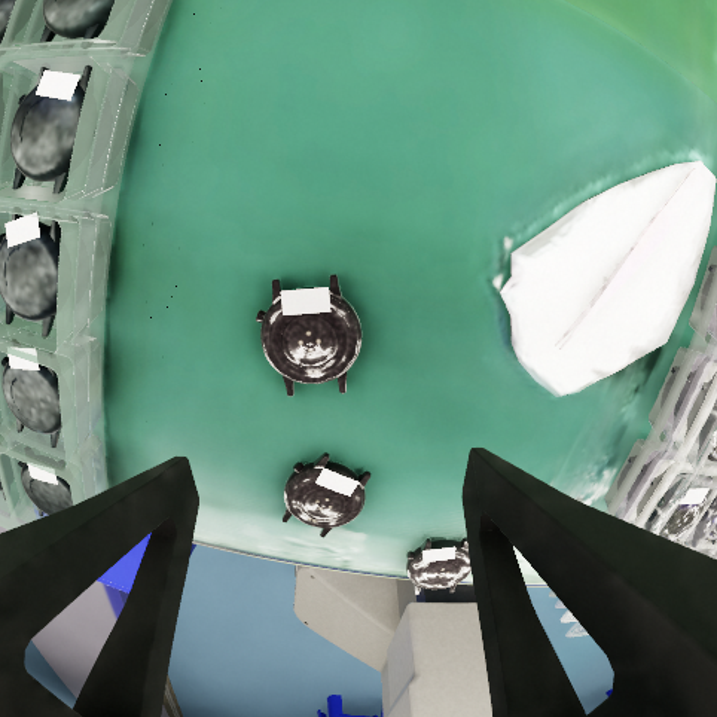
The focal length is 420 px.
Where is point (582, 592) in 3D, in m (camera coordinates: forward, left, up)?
(0.038, -0.026, -0.026)

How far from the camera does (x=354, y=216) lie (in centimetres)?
17.1

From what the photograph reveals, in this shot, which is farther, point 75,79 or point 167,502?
point 75,79

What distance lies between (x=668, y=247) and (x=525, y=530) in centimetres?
19.1

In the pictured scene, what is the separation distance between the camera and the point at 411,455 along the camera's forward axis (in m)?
0.218

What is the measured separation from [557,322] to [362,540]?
17.0cm

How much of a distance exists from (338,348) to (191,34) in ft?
0.520

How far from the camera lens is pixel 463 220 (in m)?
0.172

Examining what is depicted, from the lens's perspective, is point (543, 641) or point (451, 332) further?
point (451, 332)

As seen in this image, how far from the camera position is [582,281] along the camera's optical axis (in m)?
0.175

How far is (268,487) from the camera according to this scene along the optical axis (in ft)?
0.740

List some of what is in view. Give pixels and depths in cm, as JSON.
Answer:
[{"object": "white cloth", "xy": [561, 278], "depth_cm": 17.4}]

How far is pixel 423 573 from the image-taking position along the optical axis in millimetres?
240

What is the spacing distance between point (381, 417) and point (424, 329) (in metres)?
0.050

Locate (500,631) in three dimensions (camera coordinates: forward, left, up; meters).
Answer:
(0.061, -0.026, -0.048)

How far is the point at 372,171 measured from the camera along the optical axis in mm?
164

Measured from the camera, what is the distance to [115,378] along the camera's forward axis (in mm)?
198

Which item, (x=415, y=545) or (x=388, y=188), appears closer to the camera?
(x=388, y=188)
